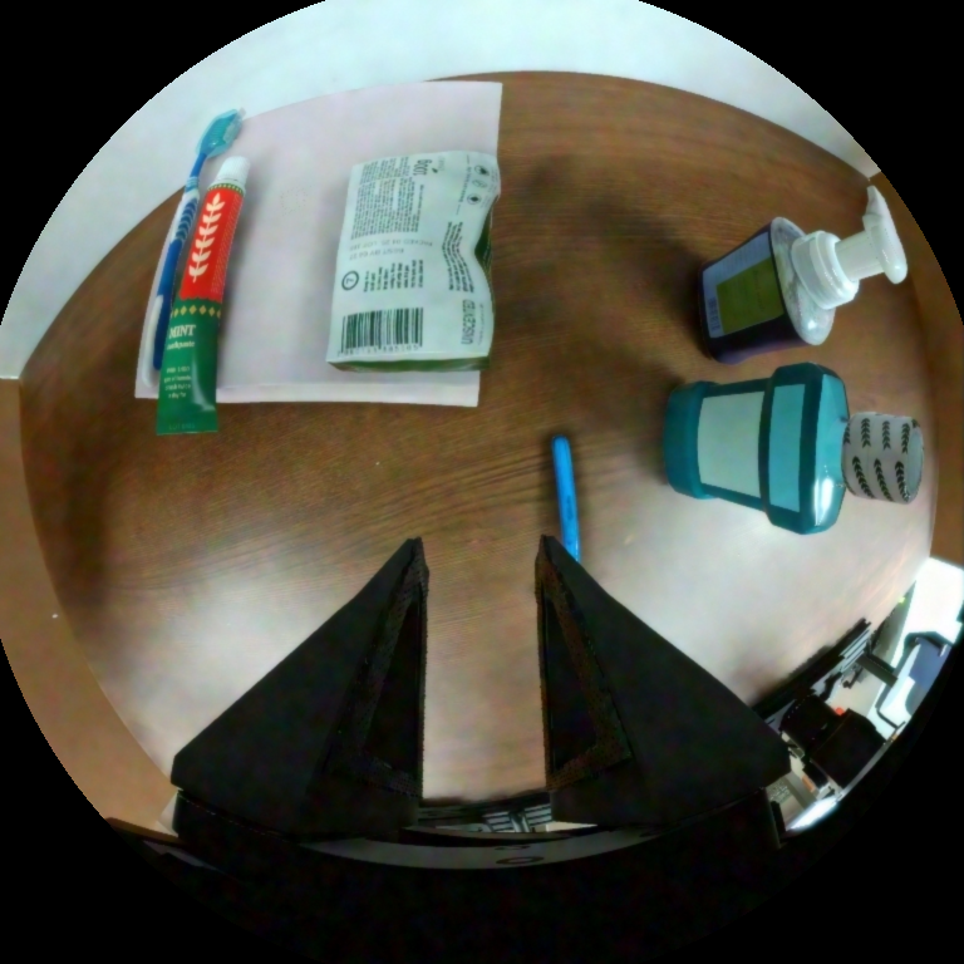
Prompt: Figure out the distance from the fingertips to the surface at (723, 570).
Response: Approximately 25.5 centimeters

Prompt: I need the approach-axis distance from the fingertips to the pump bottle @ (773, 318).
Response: Approximately 9.3 centimeters

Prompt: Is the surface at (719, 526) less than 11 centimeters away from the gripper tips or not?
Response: No

